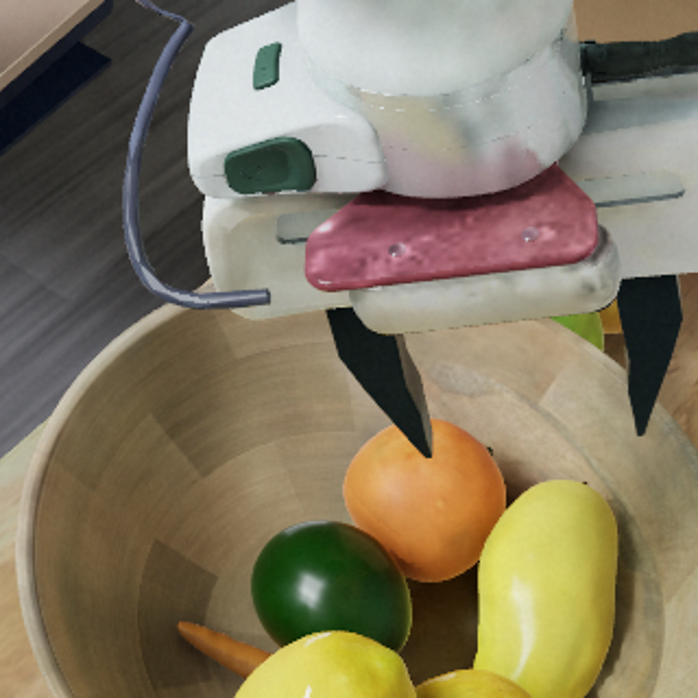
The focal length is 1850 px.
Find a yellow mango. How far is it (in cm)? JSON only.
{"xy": [528, 635], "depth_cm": 82.0}
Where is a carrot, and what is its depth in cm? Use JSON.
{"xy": [221, 644], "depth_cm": 83.1}
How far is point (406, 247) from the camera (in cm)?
59.3
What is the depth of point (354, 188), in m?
0.60
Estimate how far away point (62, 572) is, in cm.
77.8
